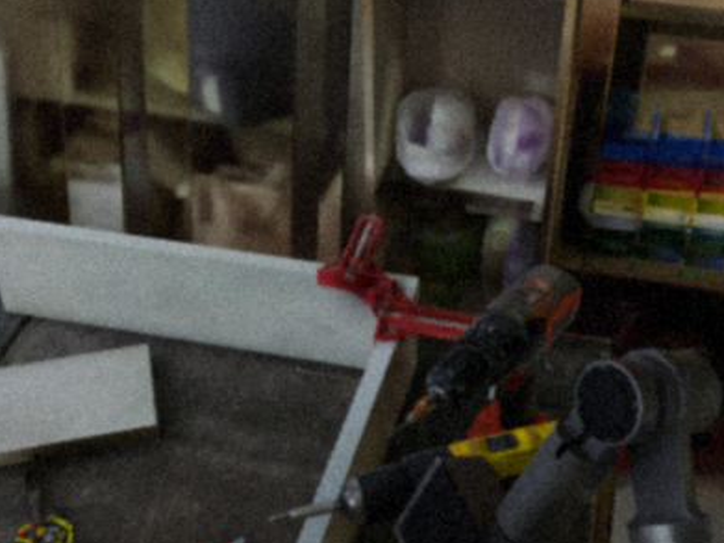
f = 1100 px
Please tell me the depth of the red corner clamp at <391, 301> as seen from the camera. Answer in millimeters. 1095
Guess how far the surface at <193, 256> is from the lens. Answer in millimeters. 1158
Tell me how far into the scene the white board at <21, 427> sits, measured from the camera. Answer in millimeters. 1121
